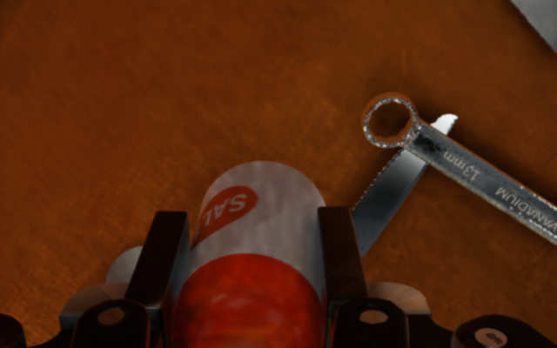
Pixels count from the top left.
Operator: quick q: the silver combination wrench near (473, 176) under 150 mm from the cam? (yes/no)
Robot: no
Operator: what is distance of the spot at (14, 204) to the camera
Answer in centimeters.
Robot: approximately 24.0 cm
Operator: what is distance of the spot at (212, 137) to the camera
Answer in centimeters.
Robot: approximately 22.3 cm
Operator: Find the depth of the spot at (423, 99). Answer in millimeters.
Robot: approximately 212 mm
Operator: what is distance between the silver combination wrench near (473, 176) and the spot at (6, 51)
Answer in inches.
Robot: approximately 6.5 in
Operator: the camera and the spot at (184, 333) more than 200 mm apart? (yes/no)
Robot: no
